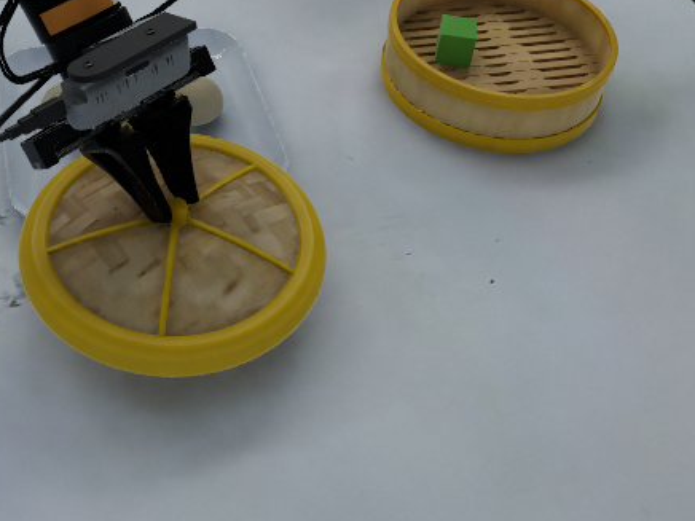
The z-distance from the camera to the steamer basket located at (563,35) is 91.8 centimeters.
Seen from the camera, pixel (429,110) lies at a depth of 82.4 centimeters.
The difference in camera distance, pixel (220,161) minus pixel (150,80), is 17.5 centimeters.
Along the camera's viewing axis, pixel (206,191) is 64.8 centimeters out.
The camera is separated from pixel (271,233) by 64.7 centimeters.
From the camera's viewpoint, the farther of pixel (530,125) and pixel (78,270) is pixel (530,125).
Measured point to point, the steamer basket located at (563,35) and pixel (530,125) are 16.0 centimeters apart.
